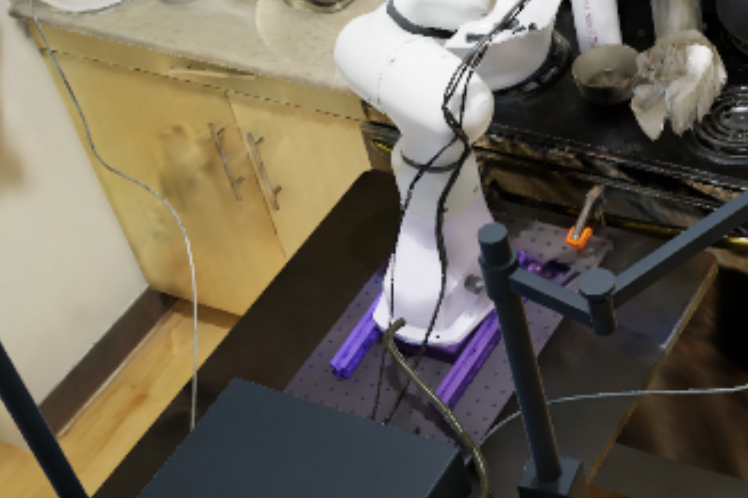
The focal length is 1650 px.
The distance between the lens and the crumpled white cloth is 2.52 meters.
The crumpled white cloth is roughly 0.17 meters across.
